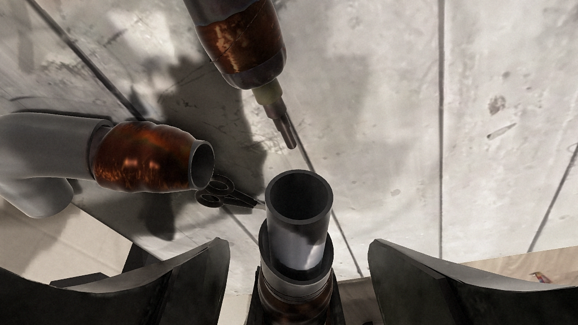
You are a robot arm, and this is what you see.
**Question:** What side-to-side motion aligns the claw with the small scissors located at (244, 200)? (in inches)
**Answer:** left by 1.6 in

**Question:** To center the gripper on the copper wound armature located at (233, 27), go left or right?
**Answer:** left

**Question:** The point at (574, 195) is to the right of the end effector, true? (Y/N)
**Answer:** Y

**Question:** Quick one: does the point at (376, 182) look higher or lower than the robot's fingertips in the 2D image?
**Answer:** higher

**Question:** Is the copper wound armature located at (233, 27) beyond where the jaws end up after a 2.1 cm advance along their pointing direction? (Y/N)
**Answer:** Y

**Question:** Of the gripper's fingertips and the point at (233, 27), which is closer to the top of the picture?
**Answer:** the point at (233, 27)

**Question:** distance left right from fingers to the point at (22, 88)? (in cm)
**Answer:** left by 15.7 cm

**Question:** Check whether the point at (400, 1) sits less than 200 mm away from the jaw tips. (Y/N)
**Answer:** Y

